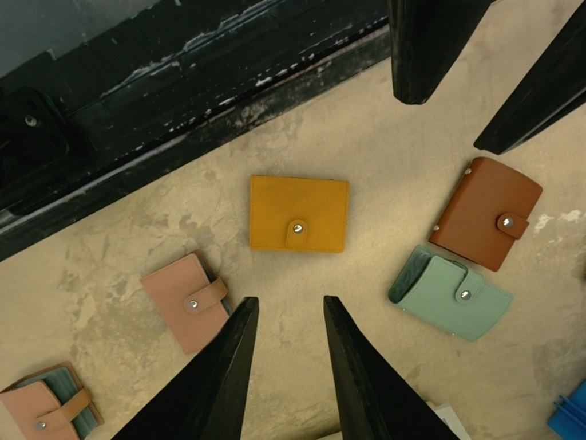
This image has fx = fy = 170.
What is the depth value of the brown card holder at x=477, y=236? Roughly 19.0 cm.
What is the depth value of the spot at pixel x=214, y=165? Roughly 20.1 cm.
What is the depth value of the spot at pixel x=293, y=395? Roughly 23.6 cm.
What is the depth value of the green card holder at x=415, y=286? Roughly 18.6 cm.
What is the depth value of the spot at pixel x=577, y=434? Roughly 21.6 cm.
